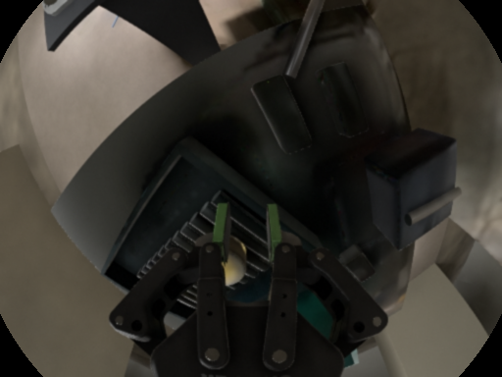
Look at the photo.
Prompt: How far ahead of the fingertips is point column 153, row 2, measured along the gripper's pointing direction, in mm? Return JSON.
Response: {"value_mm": 192}

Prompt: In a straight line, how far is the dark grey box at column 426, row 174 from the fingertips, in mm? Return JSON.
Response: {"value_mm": 192}

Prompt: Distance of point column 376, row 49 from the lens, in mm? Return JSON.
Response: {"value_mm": 153}

